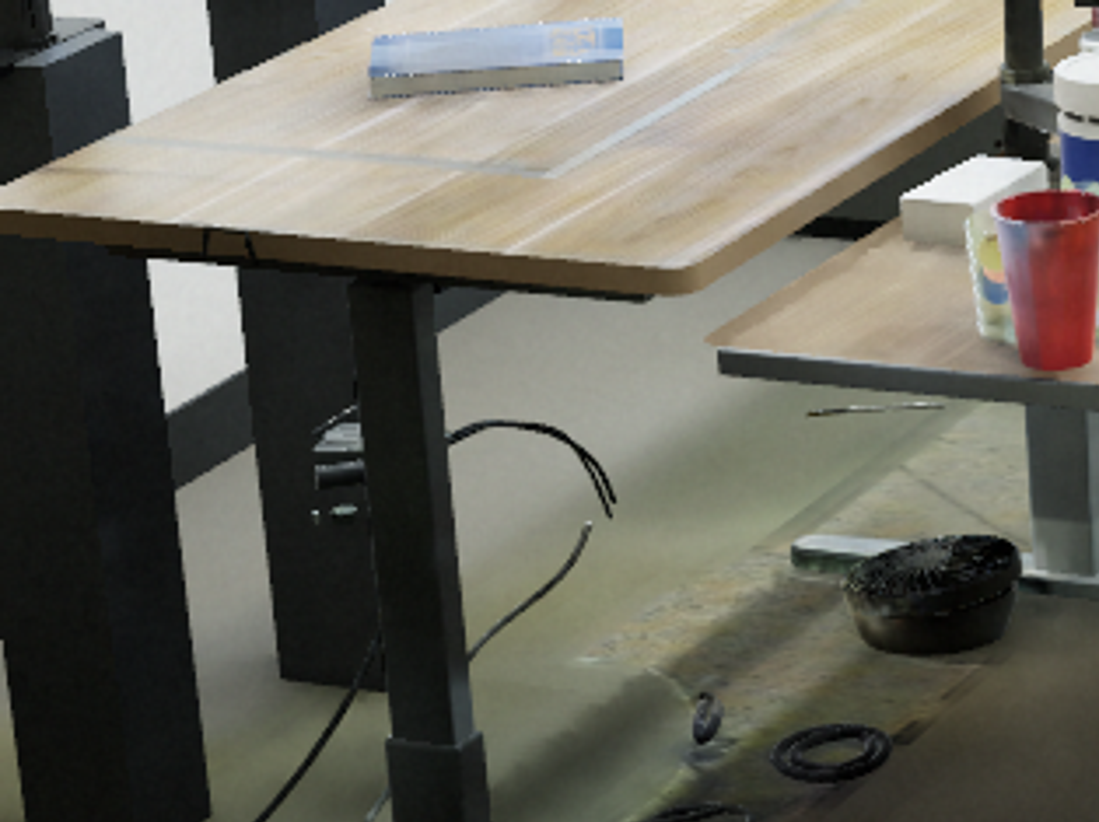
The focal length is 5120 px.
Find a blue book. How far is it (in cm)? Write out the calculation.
Pixel: (547, 50)
Edge pixels: (367, 68), (622, 48)
Apparent span = sqrt((622 - 367)**2 + (68 - 48)**2) = 256 px
Physical span ~ 24.3 cm
Depth = focal length * physical span / apparent span = 5120 * 24.3 / 256 = 486.0 cm
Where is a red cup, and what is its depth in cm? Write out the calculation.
Pixel: (1055, 313)
Edge pixels: (1050, 188), (1050, 369)
Apparent span = 369 - 188 = 181 px
Physical span ~ 15.2 cm
Depth = focal length * physical span / apparent span = 5120 * 15.2 / 181 = 430.0 cm
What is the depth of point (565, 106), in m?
4.80
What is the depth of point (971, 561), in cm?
579.8
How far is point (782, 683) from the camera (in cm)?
574.5
